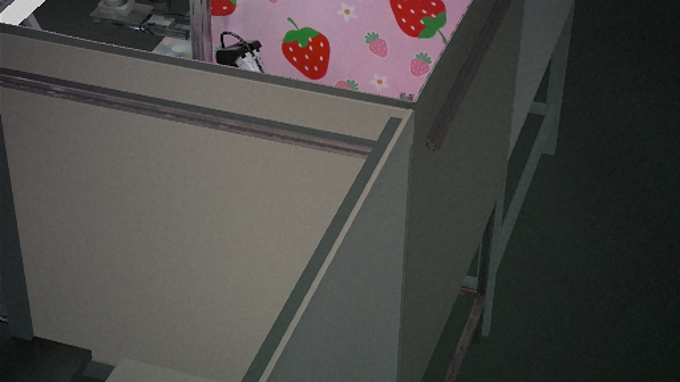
Query: quick q: the spot at (424,287) farther from cam than the spot at (308,86)? Answer in JSON.
Result: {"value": true}
Query: Is distance camera to the spot at (201,21) smaller than 200cm? Answer in JSON.
Result: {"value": false}
Query: More than 500cm between the camera and the spot at (482,105)? Answer in JSON.
Result: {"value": false}
Query: distance from camera to the spot at (420,199) in cm? Answer in JSON.
Result: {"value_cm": 315}
Query: So how far away from us is the spot at (496,206) in this picture in cm? Answer in JSON.
Result: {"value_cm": 452}
